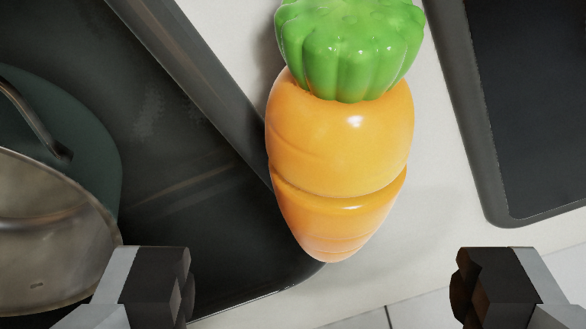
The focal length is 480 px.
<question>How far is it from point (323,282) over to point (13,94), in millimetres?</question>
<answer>143 mm</answer>
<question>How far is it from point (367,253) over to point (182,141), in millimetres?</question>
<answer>100 mm</answer>
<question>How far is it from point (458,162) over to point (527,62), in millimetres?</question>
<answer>44 mm</answer>
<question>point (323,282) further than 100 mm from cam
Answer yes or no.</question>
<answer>yes</answer>
